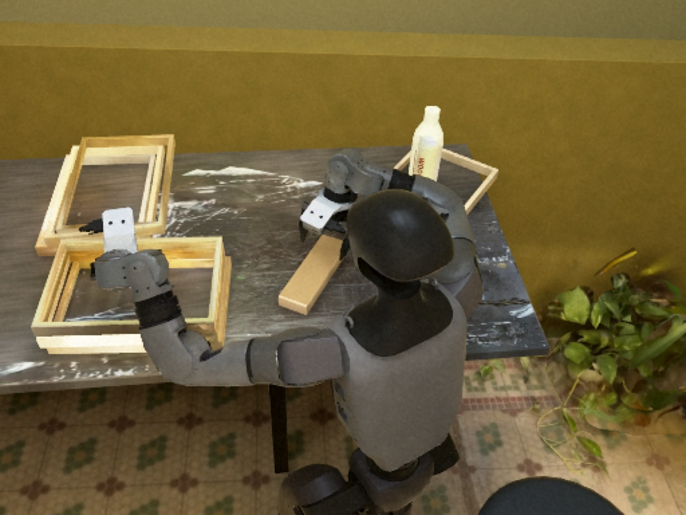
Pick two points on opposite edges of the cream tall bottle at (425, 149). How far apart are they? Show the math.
Actual size ~ 6.3 cm
Opposite edges: (411, 148), (441, 152)
Apparent size = sqrt((441 - 411)**2 + (152 - 148)**2) = 30 px
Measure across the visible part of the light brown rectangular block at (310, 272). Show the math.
Actual size ~ 6.5 cm
Opposite edges: (300, 265), (326, 283)
Apparent size = sqrt((326 - 300)**2 + (283 - 265)**2) = 32 px
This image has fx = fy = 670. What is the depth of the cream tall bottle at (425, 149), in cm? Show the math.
Distance from the camera = focal length * actual size / apparent size = 670 * 6.3 / 30 = 140.7 cm
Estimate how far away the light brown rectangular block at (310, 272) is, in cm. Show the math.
Distance from the camera = focal length * actual size / apparent size = 670 * 6.5 / 32 = 136.1 cm
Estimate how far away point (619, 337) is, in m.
1.988
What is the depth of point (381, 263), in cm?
81.7
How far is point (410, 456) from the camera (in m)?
1.088
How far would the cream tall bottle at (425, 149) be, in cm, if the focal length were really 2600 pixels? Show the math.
Distance from the camera = focal length * actual size / apparent size = 2600 * 6.3 / 30 = 546.0 cm
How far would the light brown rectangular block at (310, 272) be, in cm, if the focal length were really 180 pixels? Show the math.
Distance from the camera = focal length * actual size / apparent size = 180 * 6.5 / 32 = 36.6 cm
